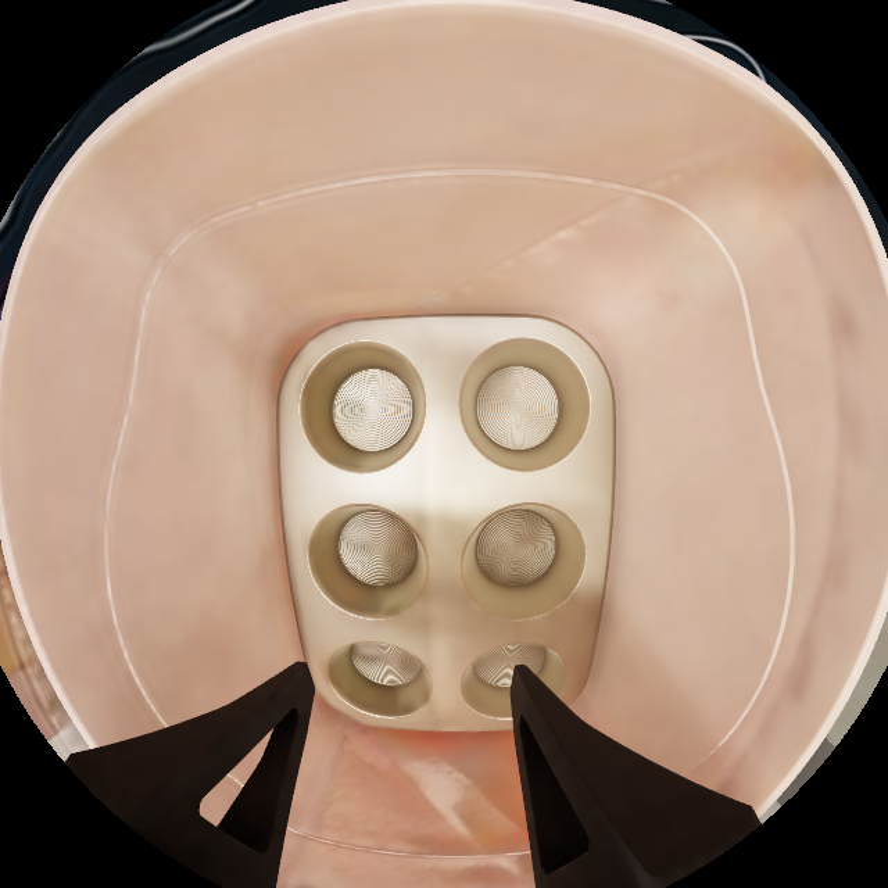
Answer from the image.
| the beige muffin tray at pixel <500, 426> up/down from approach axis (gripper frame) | 0.059 metres up |
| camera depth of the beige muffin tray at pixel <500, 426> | 0.190 metres |
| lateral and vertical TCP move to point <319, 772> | 0.066 metres left and 0.139 metres down |
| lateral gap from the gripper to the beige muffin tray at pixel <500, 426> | 0.042 metres right |
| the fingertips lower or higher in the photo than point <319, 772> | higher |
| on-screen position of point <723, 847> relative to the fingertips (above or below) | below |
